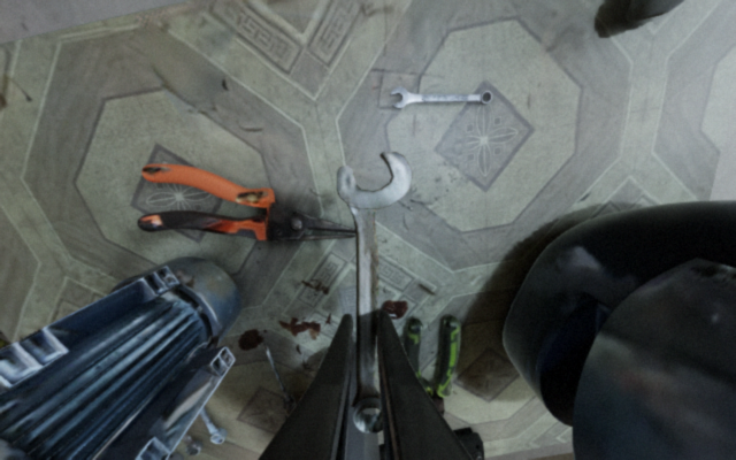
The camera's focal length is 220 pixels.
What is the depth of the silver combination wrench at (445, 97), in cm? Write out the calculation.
True size ~ 9.6 cm
Edges: (401, 97), (491, 97)
Size in the image = 491 - 401 = 90 px
Distance from the camera = focal length * true size / size in the image = 220 * 9.6 / 90 = 23.5 cm
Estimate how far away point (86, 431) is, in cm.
13.5
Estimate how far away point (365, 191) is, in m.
0.084
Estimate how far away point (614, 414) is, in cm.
15.0
